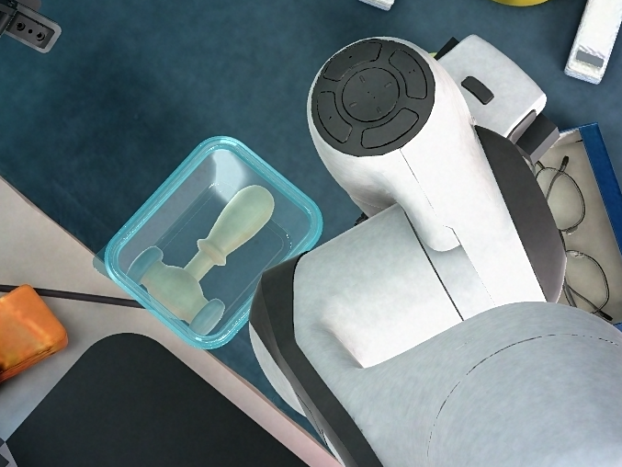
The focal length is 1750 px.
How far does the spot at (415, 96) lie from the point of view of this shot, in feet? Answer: 3.0 feet.
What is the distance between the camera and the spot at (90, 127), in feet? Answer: 4.6 feet.
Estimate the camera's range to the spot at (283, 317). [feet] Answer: 3.1 feet.
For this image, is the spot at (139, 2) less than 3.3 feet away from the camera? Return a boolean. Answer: False
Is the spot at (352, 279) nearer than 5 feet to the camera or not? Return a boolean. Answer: True
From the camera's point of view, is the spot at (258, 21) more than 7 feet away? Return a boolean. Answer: False
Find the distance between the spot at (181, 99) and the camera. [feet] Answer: 4.6 feet.
